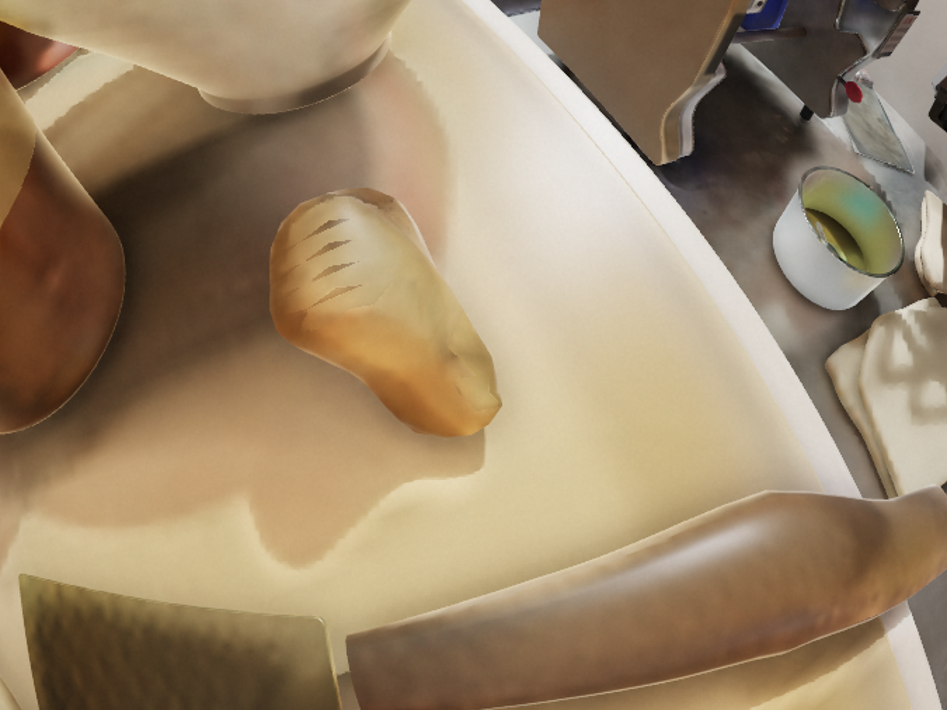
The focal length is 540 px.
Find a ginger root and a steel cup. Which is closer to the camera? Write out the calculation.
Ginger root: at (394, 317), depth ≈ 8.4 cm
Steel cup: at (881, 257), depth ≈ 40.9 cm
Compare the depths: 8.4 < 40.9
Closer to the camera: ginger root
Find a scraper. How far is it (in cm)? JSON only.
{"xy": [759, 595], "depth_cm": 6.9}
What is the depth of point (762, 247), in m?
0.47
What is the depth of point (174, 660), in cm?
8.3
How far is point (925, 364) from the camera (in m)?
0.37
